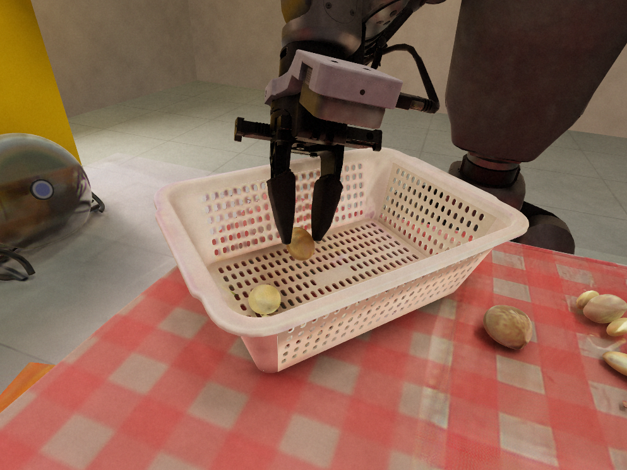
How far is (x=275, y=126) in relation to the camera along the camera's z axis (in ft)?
0.87

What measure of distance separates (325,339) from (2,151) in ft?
5.98

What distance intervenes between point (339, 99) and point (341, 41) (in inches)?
3.18

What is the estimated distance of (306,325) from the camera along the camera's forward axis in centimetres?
27.3

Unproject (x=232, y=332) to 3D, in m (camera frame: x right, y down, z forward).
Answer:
(-0.049, 0.059, 0.229)

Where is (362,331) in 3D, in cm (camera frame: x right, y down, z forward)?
(4.5, 8.9, 34.7)

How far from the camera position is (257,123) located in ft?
0.90

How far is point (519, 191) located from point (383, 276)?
0.48 metres

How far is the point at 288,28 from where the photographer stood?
258mm

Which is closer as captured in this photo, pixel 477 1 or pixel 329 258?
pixel 329 258

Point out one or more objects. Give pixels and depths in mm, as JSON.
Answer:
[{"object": "perforated plastic basket", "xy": [376, 168], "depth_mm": 502}, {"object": "dark transparent dome", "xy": [26, 215], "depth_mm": 1593}]

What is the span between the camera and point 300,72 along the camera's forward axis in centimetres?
22.2

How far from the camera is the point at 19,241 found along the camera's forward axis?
1604 mm

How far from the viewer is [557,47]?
45.5 centimetres

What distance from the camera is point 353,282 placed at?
1.327 ft

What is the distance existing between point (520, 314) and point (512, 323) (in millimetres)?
18

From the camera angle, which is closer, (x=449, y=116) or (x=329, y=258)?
(x=329, y=258)
